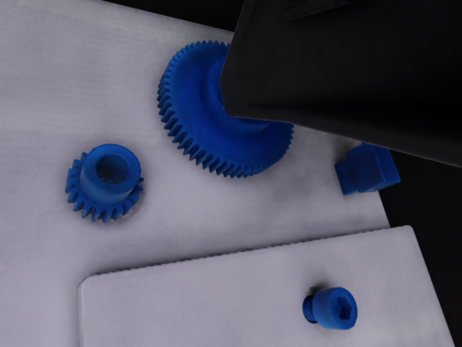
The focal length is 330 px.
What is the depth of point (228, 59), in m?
0.091
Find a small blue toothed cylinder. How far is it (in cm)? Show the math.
Location: (80, 177)
Endpoints: (67, 193), (140, 174)
Size in pixels = √((140 − 67)² + (193 − 174)²) = 75 px
True size ≈ 2.2 cm
Distance from the camera = focal length × true size / size in pixels = 330 × 2.2 / 75 = 9.7 cm
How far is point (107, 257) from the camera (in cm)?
10.3
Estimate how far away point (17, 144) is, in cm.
10.2
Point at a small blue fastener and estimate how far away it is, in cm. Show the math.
Location: (341, 308)
Endpoints: (302, 308), (357, 308)
Size in pixels = 357 − 302 = 55 px
True size ≈ 1.8 cm
Distance from the camera = focal length × true size / size in pixels = 330 × 1.8 / 55 = 10.8 cm
